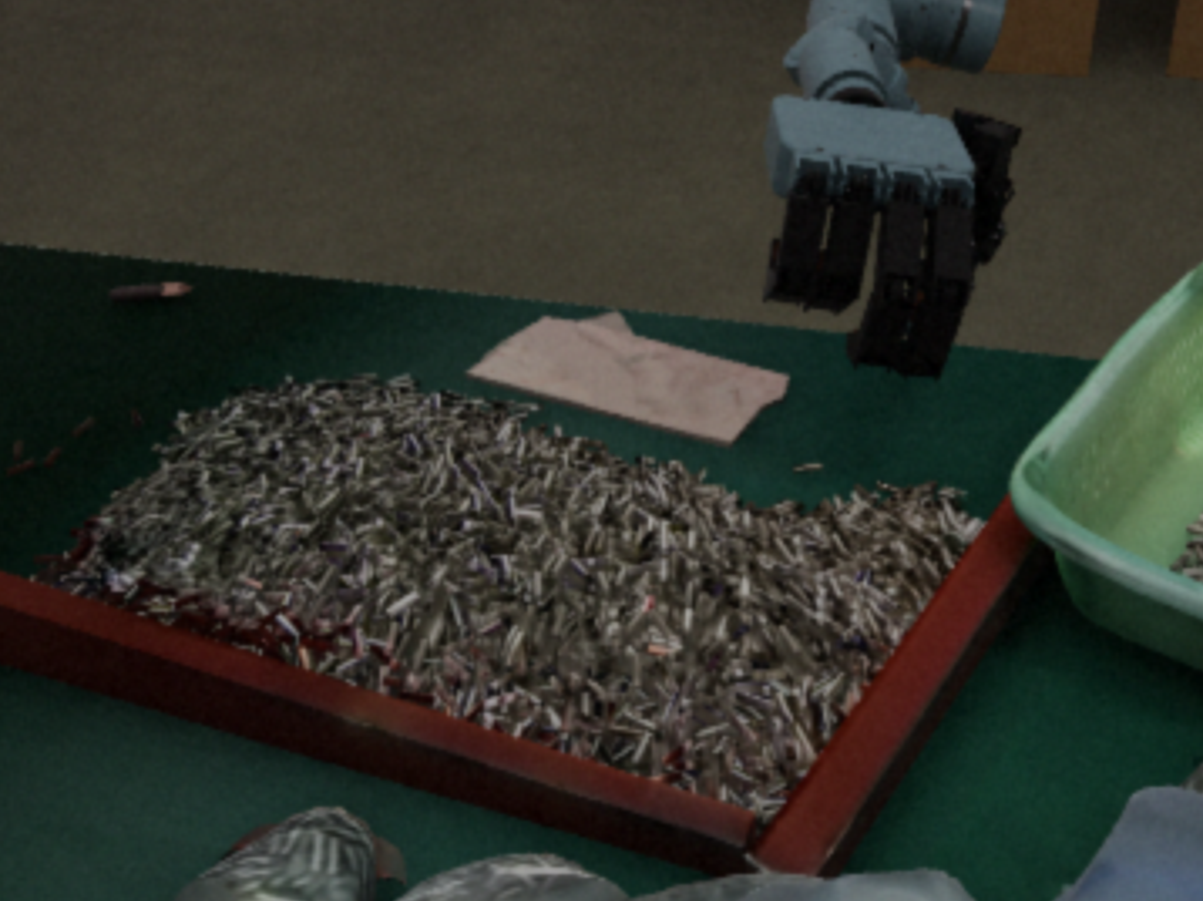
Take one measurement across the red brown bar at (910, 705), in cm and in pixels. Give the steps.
True size ~ 3.8 cm
Edge pixels: (874, 679), (936, 724)
Size in pixels = sqrt((936 - 874)**2 + (724 - 679)**2) = 77 px
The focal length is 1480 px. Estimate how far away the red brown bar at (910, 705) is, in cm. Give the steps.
Distance = focal length * true size / size in pixels = 1480 * 3.8 / 77 = 73.0 cm
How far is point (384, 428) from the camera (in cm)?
87.8
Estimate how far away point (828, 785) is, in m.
0.662
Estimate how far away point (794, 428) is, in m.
0.922
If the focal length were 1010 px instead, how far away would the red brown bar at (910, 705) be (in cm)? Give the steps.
Distance = focal length * true size / size in pixels = 1010 * 3.8 / 77 = 49.8 cm
